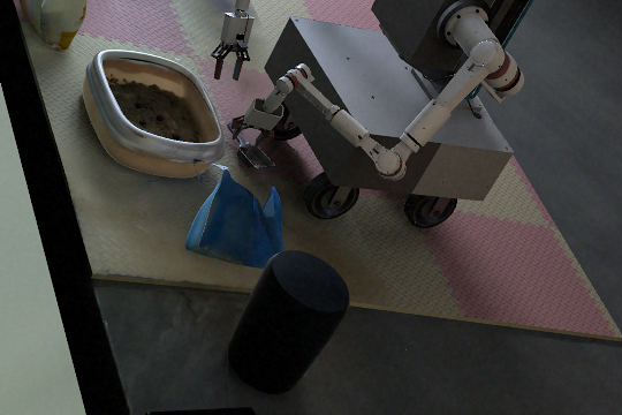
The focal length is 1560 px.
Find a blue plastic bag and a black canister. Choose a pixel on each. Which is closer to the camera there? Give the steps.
Blue plastic bag: at (233, 219), depth ≈ 421.5 cm
Black canister: at (303, 293), depth ≈ 377.3 cm
Comparison: 377.3 < 421.5
Answer: black canister
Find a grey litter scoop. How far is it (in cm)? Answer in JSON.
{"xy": [249, 150], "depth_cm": 470.0}
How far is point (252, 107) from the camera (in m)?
4.275
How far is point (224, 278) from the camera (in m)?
4.182
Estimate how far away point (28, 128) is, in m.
4.333
